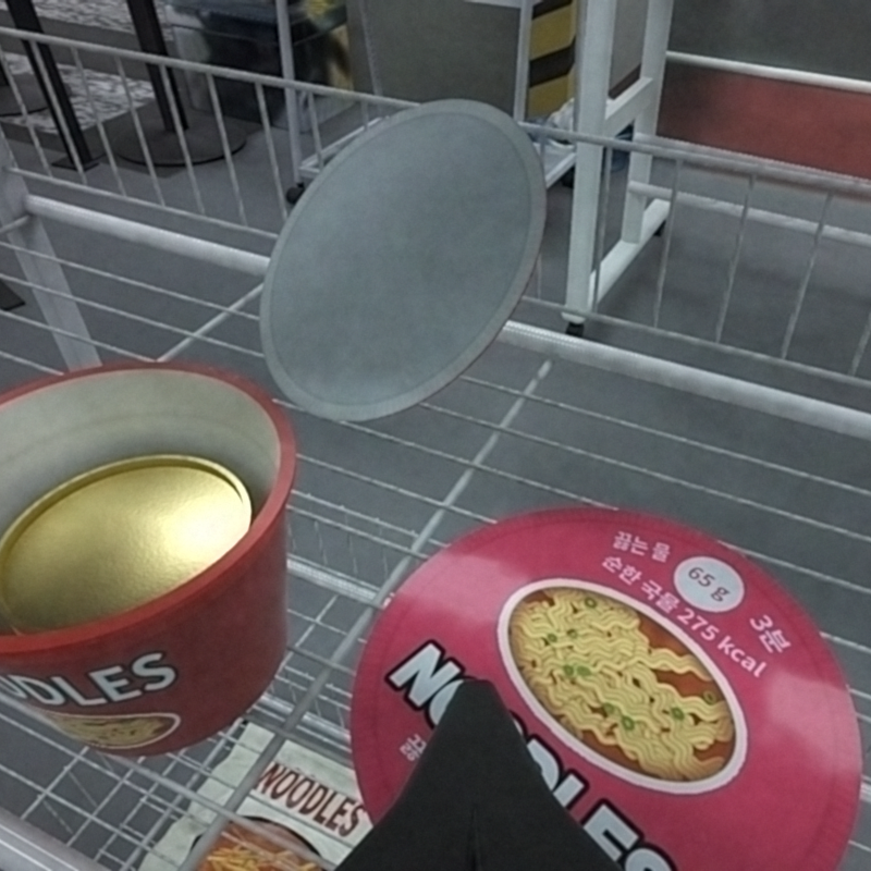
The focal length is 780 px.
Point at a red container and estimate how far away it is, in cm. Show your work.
Location: (131, 687)
Opposite edges: (10, 693), (204, 366)
Size in pixels = sqrt((204 - 10)^2 + (693 - 366)^2) = 380 px
Real size ≈ 9.1 cm
Depth = focal length * real size / size in pixels = 780 * 9.1 / 380 = 18.7 cm
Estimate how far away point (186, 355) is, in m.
1.31
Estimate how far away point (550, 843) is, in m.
0.07
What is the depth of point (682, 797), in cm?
13.1
